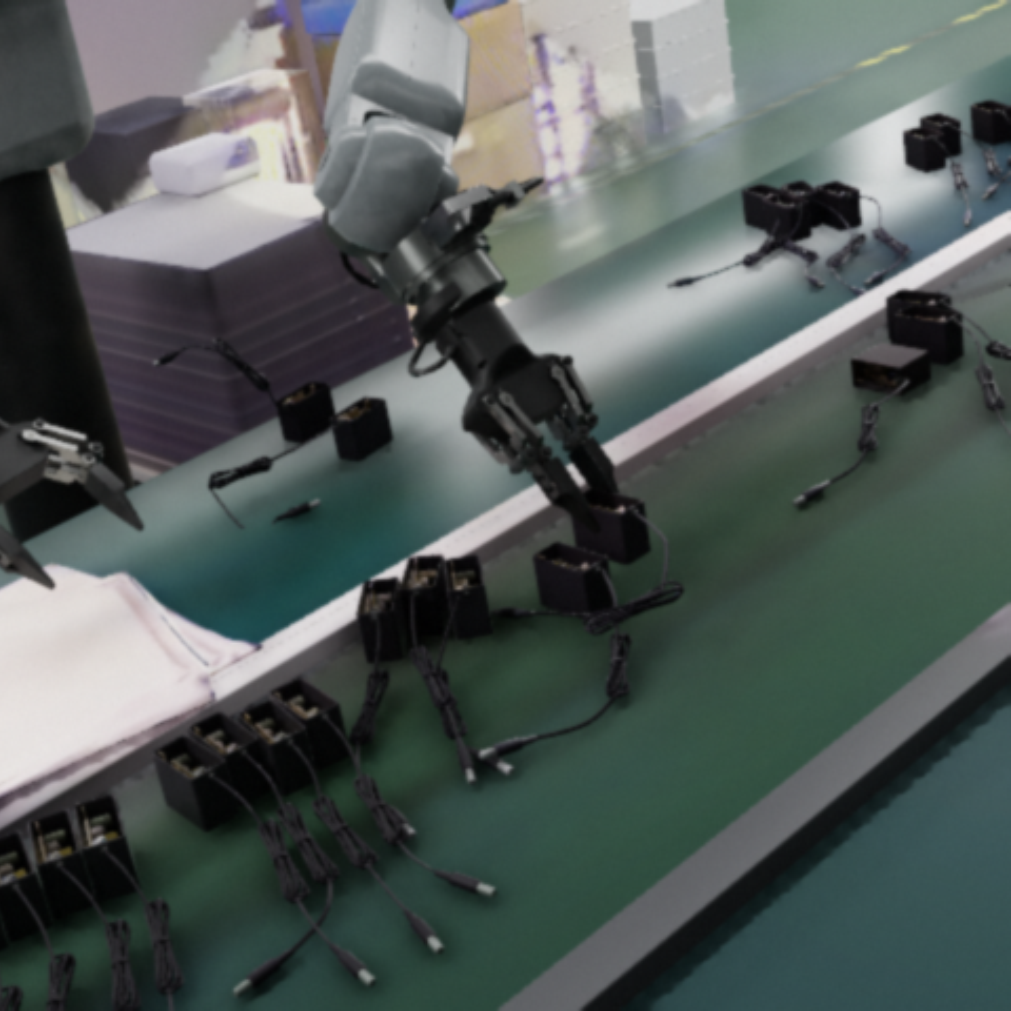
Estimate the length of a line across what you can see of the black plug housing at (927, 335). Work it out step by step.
Actual span ≈ 5.4 cm
Endpoints: (895, 335), (962, 335)
Span in the image = 962 - 895 = 67 px
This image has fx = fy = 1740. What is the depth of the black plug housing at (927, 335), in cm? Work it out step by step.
Depth = focal length × actual span / span in the image = 1740 × 5.4 / 67 = 140.2 cm
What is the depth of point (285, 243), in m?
2.06
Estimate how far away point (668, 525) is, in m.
1.30
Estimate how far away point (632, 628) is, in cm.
117.5
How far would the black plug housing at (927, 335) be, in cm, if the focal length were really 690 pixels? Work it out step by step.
Depth = focal length × actual span / span in the image = 690 × 5.4 / 67 = 55.6 cm
